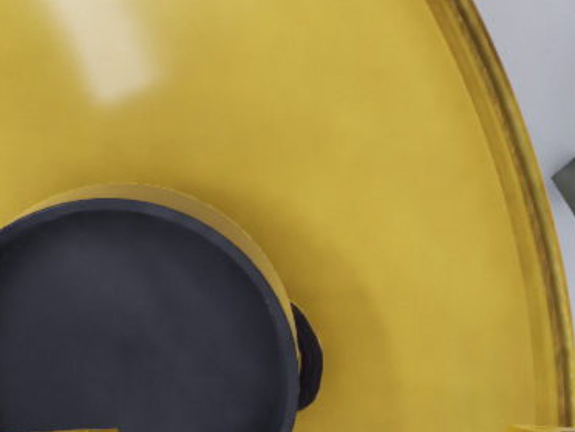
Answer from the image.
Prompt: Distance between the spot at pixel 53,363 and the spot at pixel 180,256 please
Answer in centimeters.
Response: 4.8 centimeters

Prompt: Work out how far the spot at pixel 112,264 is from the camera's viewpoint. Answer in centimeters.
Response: 25.8 centimeters

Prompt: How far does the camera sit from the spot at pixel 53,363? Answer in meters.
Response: 0.266 meters

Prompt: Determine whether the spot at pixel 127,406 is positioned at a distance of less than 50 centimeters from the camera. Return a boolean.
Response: true

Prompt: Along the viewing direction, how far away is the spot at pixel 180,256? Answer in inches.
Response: 10.0 inches

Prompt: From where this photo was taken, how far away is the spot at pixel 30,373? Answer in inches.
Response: 10.5 inches

